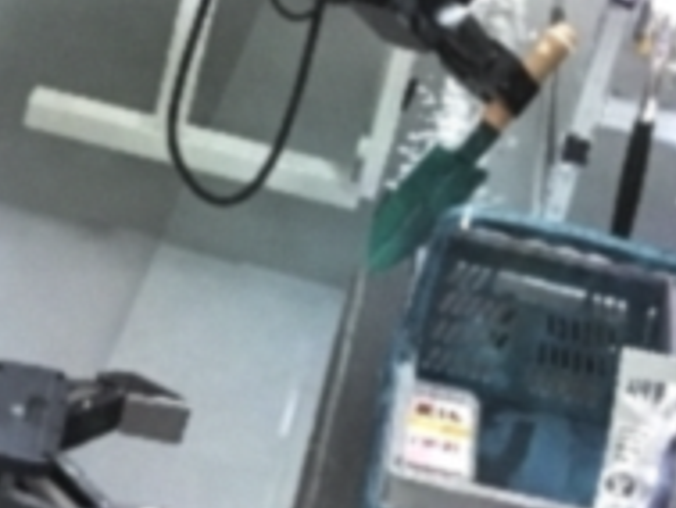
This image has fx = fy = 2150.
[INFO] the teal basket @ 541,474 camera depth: 1.60 metres
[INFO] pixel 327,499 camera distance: 1.53 metres
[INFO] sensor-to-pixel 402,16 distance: 1.40 metres
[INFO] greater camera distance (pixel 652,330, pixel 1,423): pixel 652,330
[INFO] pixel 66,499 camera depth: 1.18 metres
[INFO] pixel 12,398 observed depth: 1.21 metres
